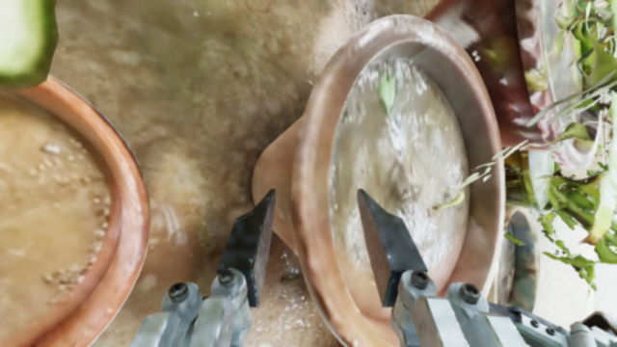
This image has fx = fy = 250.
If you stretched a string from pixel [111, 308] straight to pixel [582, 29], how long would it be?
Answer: Around 683 mm.
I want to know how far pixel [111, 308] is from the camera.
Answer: Around 147 mm.
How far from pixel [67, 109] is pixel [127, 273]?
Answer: Around 103 mm.
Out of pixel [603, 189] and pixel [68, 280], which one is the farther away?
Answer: Pixel [603, 189].
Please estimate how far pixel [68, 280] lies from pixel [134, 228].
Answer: Around 53 mm.
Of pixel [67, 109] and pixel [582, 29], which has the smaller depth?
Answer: Pixel [67, 109].
